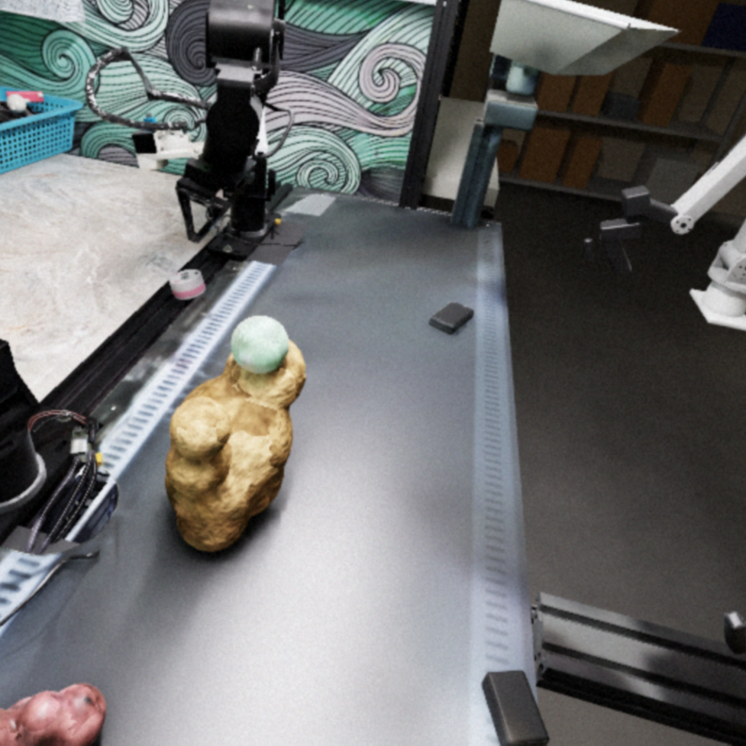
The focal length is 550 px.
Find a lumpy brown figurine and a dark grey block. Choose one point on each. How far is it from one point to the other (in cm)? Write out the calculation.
Lumpy brown figurine: at (215, 439), depth ≈ 37.9 cm
Dark grey block: at (517, 709), depth ≈ 37.5 cm
Difference across the image ≈ 27.6 cm
Depth difference = 37.9 − 37.5 = 0.4 cm
Straight-line distance = √(difference across the image² + depth difference²) = √(27.6² + 0.4²) = 27.6 cm
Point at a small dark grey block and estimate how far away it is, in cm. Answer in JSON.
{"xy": [449, 317], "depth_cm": 79.8}
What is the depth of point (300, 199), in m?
1.173
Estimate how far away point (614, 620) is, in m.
0.428
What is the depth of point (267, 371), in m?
0.433
